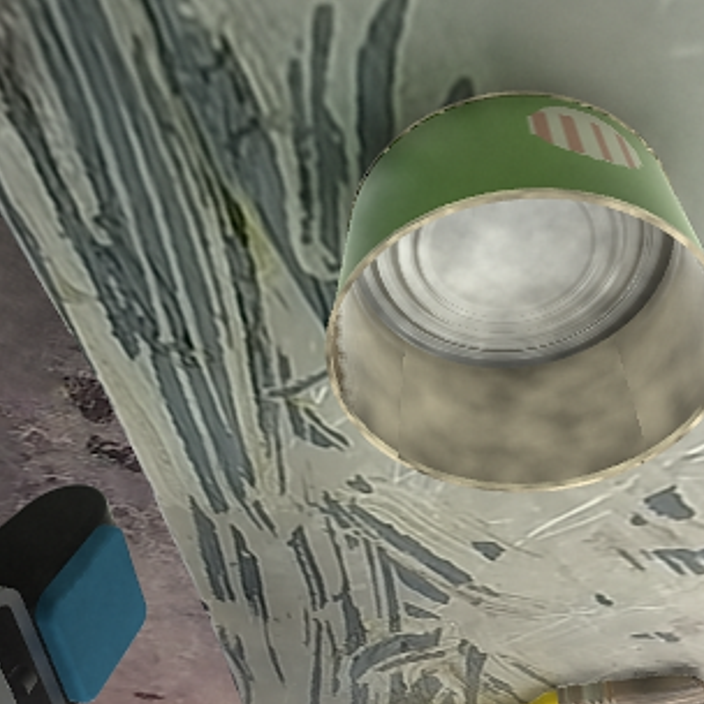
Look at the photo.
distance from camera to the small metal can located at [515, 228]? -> The small metal can located at [515, 228] appears at a camera distance of 21.9 centimetres.
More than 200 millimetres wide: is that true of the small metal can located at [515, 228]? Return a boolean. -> False
